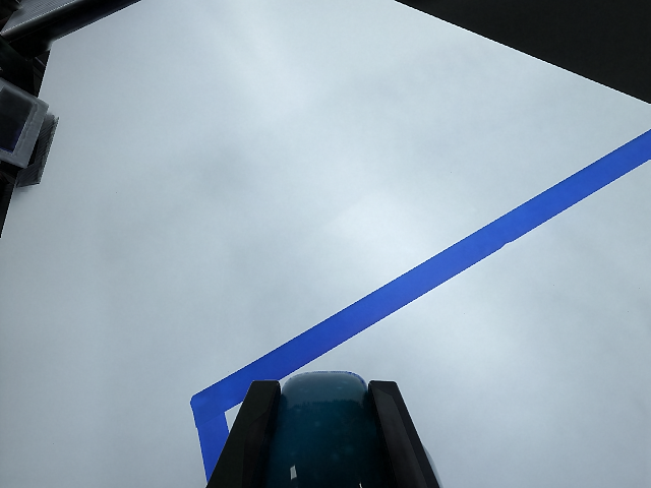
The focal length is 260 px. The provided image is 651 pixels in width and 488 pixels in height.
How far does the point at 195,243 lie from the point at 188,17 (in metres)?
0.737

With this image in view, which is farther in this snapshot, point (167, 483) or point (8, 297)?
point (8, 297)

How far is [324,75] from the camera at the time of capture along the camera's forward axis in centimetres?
40.6

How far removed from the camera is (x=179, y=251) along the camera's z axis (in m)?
0.292

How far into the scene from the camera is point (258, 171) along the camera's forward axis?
33.0cm

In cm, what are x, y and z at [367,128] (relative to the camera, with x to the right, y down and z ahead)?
(5.4, -14.8, 32.7)

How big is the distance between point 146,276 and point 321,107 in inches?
12.37

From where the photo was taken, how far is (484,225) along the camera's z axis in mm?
233

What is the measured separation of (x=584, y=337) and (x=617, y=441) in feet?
0.195

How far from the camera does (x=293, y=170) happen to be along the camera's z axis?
1.042ft

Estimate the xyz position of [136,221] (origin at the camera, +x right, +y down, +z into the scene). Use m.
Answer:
(-0.245, -0.030, 0.331)

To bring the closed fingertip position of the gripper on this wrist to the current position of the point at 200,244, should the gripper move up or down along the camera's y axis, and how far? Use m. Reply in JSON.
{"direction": "up", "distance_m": 0.044}

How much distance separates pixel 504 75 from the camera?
1.058 feet

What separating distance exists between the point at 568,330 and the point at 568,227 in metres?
0.090

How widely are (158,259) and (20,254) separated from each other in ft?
0.749

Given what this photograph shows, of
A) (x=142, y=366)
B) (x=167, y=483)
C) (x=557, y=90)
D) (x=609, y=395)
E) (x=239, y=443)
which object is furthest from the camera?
(x=557, y=90)

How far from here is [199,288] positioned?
263 millimetres

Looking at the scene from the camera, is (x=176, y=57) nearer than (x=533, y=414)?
No

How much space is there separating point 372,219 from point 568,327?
171 millimetres

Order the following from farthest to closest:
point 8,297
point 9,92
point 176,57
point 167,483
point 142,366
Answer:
point 176,57 → point 9,92 → point 8,297 → point 142,366 → point 167,483

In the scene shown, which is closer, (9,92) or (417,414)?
(417,414)

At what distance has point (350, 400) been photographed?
6.1 cm

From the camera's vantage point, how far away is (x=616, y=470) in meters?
0.146

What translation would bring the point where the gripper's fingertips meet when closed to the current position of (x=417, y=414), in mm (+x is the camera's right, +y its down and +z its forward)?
(64, 73, 110)

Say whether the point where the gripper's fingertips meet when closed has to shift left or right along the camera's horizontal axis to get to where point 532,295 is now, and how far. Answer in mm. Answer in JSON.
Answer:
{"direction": "right", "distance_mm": 161}

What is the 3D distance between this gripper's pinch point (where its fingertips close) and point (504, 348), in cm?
17.8

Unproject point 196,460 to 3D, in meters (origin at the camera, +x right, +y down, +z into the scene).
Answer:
(-0.096, 0.161, 0.191)
